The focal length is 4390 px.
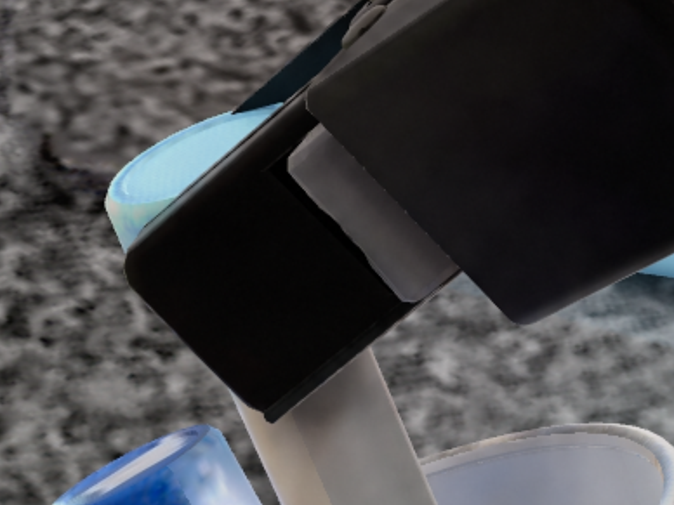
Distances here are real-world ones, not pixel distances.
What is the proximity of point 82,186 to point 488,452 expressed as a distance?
255 mm

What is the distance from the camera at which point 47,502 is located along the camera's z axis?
2.197 ft

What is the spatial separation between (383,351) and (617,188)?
14.56 inches

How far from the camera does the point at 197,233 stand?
40.4 cm

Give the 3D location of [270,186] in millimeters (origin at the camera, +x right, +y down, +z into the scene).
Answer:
(-6, -6, 399)

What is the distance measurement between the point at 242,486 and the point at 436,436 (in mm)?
216

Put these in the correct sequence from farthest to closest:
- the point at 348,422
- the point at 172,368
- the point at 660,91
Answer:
the point at 172,368 → the point at 348,422 → the point at 660,91

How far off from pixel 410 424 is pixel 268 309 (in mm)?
291

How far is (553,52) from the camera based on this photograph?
331 mm

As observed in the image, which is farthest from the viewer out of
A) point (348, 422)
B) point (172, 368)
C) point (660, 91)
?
point (172, 368)

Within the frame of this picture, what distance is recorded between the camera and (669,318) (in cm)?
72.5

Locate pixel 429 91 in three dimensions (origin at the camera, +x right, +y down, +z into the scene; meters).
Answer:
(0.007, -0.013, 0.348)

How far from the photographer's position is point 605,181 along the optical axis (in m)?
0.340

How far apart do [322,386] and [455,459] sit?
70mm

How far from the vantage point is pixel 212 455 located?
477mm

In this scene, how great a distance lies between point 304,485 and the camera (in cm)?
42.4

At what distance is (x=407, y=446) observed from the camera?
0.428 m

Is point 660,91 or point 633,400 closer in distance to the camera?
point 660,91

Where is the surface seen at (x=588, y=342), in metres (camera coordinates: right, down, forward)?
(0.041, 0.015, 0.717)

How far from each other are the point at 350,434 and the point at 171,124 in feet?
1.081

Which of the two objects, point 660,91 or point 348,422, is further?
point 348,422

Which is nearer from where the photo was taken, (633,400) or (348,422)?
(348,422)

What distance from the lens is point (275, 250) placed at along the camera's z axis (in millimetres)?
402
